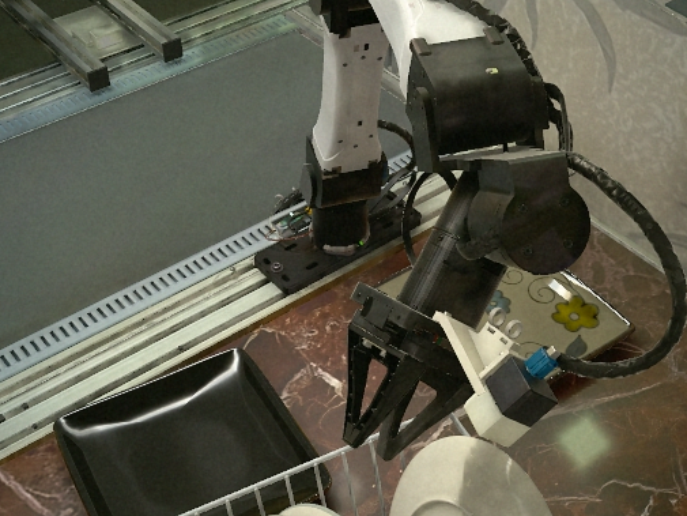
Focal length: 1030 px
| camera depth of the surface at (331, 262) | 1.15 m. |
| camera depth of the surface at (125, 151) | 1.34 m. |
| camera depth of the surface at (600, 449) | 0.97 m. |
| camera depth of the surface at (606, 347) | 1.04 m. |
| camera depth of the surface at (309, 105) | 1.42 m. |
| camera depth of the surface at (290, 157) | 1.33 m. |
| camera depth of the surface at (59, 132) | 1.37 m. |
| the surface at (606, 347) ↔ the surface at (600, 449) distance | 0.12 m. |
